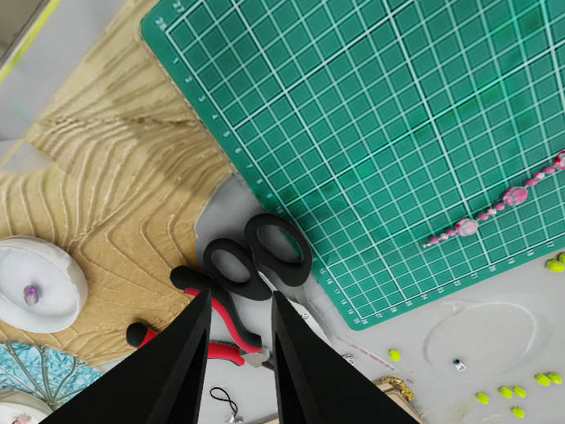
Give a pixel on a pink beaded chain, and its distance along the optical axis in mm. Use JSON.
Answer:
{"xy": [562, 158], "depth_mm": 159}

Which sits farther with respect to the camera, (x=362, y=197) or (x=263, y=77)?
(x=362, y=197)

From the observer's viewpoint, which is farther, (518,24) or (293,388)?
(518,24)

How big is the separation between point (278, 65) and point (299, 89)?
0.046ft

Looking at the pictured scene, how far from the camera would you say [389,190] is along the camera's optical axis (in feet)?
0.524

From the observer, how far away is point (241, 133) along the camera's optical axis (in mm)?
137

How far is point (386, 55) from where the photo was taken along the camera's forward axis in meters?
0.131

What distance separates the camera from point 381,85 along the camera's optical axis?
0.136m

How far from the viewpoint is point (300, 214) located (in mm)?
160

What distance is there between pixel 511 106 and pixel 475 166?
29 mm

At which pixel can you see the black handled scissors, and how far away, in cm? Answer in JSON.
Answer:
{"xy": [288, 274], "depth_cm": 16.9}

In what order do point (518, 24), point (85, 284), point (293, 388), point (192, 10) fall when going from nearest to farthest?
point (293, 388) < point (192, 10) < point (518, 24) < point (85, 284)

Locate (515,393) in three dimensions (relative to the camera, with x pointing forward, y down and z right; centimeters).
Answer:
(24.5, 13.7, 17.0)

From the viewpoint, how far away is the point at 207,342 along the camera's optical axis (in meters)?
0.100

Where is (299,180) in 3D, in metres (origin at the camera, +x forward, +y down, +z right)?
(0.151, -0.017, 0.007)

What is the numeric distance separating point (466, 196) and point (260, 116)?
117 millimetres

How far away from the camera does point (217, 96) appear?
12.8 cm

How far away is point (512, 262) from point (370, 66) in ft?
0.474

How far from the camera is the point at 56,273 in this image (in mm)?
159
